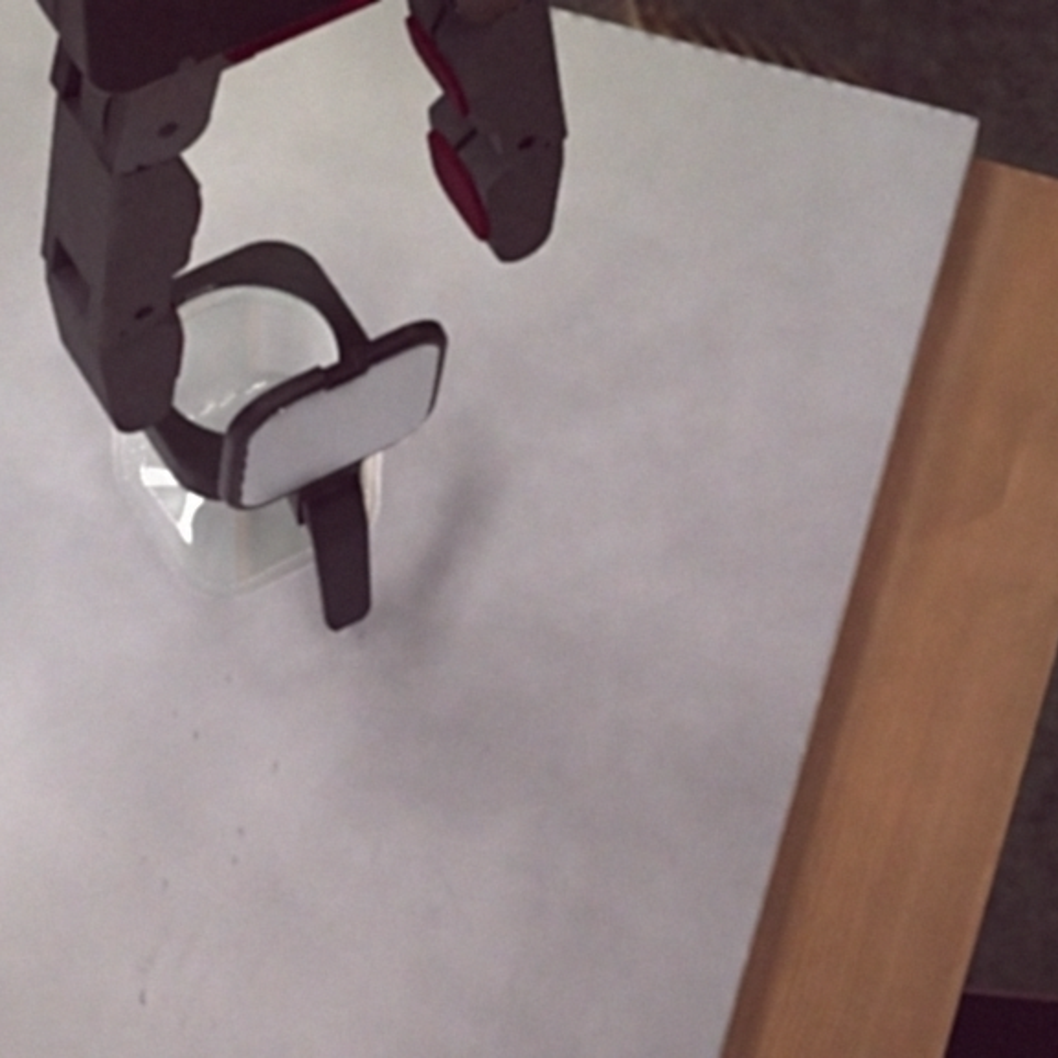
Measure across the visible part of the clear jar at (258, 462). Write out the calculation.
Physical size ≈ 11.1 cm
Endpoints: (215, 598), (321, 266)
Size in pixels = √((321 − 215)² + (598 − 266)²) = 349 px
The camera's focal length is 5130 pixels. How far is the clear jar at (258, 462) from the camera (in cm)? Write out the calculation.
Depth = focal length × physical size / size in pixels = 5130 × 11.1 / 349 = 163.2 cm
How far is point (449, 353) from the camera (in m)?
1.676
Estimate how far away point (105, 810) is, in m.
1.588
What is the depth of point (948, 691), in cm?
163.7
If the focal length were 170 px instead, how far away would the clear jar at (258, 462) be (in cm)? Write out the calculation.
Depth = focal length × physical size / size in pixels = 170 × 11.1 / 349 = 5.4 cm
